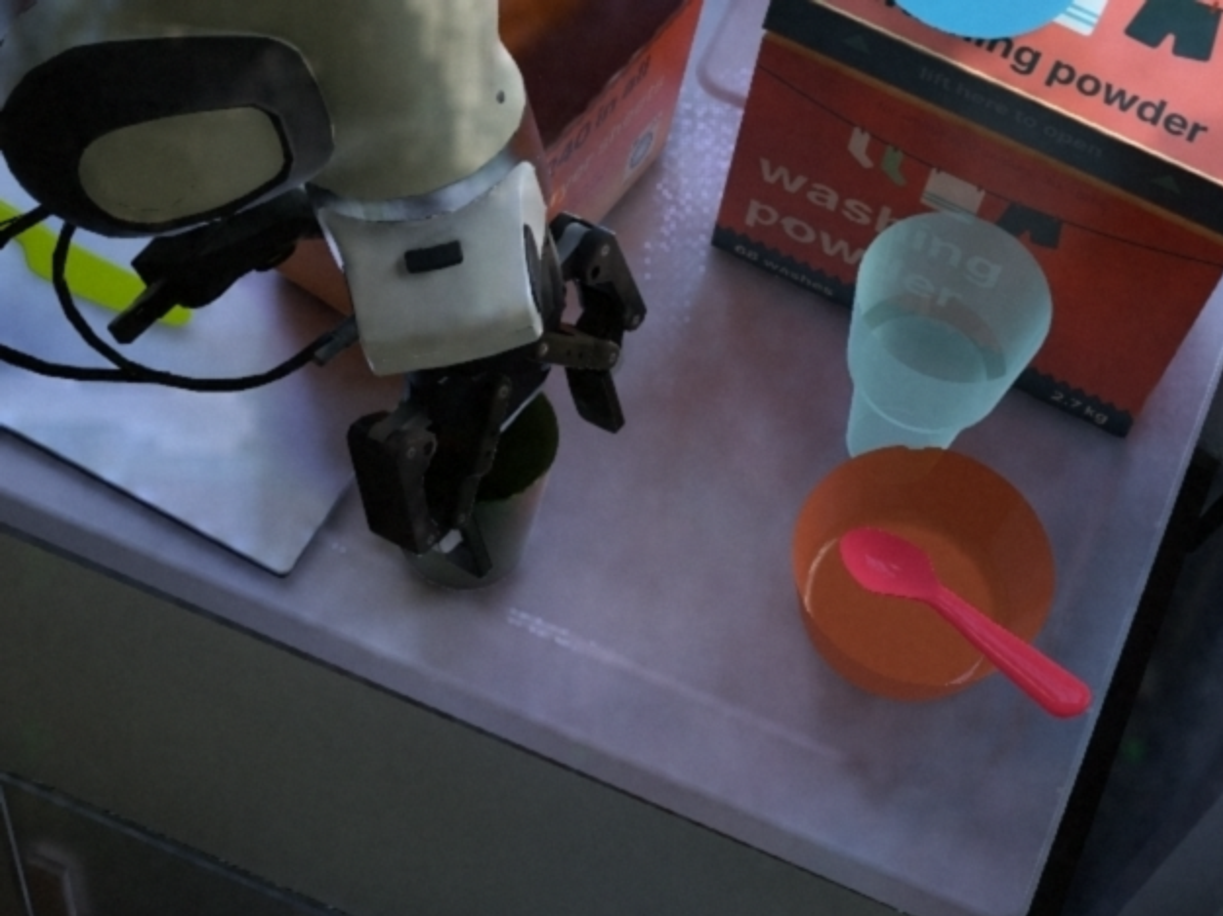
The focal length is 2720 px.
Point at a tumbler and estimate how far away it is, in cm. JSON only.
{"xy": [940, 338], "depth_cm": 125.8}
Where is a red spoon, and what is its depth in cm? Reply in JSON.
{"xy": [878, 567], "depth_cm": 125.6}
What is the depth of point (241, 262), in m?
1.039
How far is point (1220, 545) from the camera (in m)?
2.171
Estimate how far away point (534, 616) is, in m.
1.227
